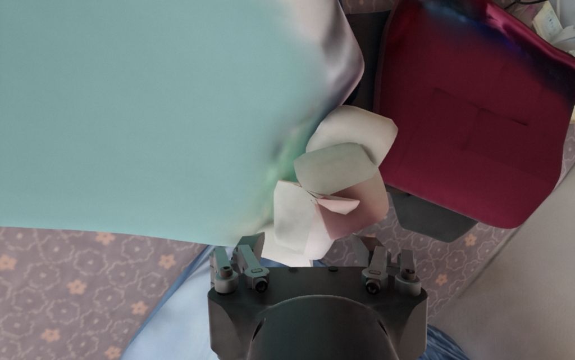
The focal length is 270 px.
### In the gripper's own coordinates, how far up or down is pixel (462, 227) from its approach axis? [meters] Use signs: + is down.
0.054

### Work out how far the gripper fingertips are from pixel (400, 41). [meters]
0.273

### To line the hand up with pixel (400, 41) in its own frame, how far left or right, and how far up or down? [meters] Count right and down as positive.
(0.119, -0.205)

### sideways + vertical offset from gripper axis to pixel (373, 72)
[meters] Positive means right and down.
(0.102, -0.184)

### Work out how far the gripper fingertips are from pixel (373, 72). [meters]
0.289

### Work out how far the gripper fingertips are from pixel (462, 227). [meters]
0.342

